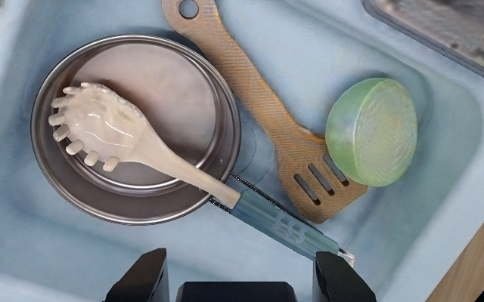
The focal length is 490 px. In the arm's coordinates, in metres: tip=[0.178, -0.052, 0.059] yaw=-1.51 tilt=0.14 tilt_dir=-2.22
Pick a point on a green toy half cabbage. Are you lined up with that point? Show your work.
Green toy half cabbage: at (362, 153)
Spot straight below the gripper: (226, 199)
Error right in the picture ~ 0.066 m
Error up in the picture ~ 0.026 m
Picture right, in the arm's axes = (cos(yaw), sin(yaw)) = (cos(-1.51), sin(-1.51)) = (0.061, -0.998)
Picture up, in the arm's axes = (-sin(yaw), cos(yaw)) = (0.998, 0.061)
Move = error right * picture right + error up * picture up = 0.066 * (0.061, -0.998) + 0.026 * (0.998, 0.061) = (0.030, -0.064) m
Target = tip + move = (0.178, -0.052) + (0.030, -0.064) = (0.208, -0.116) m
Distance to move = sqrt(0.030**2 + (-0.064)**2) = 0.071 m
Lined up (within 0.02 m)? 0.071 >= 0.02, so no
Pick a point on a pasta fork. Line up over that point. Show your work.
Pasta fork: at (127, 127)
Spot straight below the gripper: (226, 199)
Error right in the picture ~ -0.049 m
Error up in the picture ~ 0.033 m
Picture right, in the arm's axes = (cos(yaw), sin(yaw)) = (cos(-1.51), sin(-1.51)) = (0.061, -0.998)
Picture up, in the arm's axes = (-sin(yaw), cos(yaw)) = (0.998, 0.061)
Move = error right * picture right + error up * picture up = -0.049 * (0.061, -0.998) + 0.033 * (0.998, 0.061) = (0.030, 0.051) m
Target = tip + move = (0.178, -0.052) + (0.030, 0.051) = (0.208, -0.001) m
Distance to move = sqrt(0.030**2 + 0.051**2) = 0.059 m
Lined up to begin with (within 0.02 m)? 0.059 >= 0.02, so no
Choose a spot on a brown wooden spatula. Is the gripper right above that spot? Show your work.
Brown wooden spatula: at (298, 158)
Spot straight below the gripper: (226, 199)
Error right in the picture ~ 0.043 m
Error up in the picture ~ 0.009 m
Picture right, in the arm's axes = (cos(yaw), sin(yaw)) = (cos(-1.51), sin(-1.51)) = (0.061, -0.998)
Picture up, in the arm's axes = (-sin(yaw), cos(yaw)) = (0.998, 0.061)
Move = error right * picture right + error up * picture up = 0.043 * (0.061, -0.998) + 0.009 * (0.998, 0.061) = (0.012, -0.042) m
Target = tip + move = (0.178, -0.052) + (0.012, -0.042) = (0.190, -0.094) m
Distance to move = sqrt(0.012**2 + (-0.042)**2) = 0.044 m
Lined up (within 0.02 m)? 0.044 >= 0.02, so no
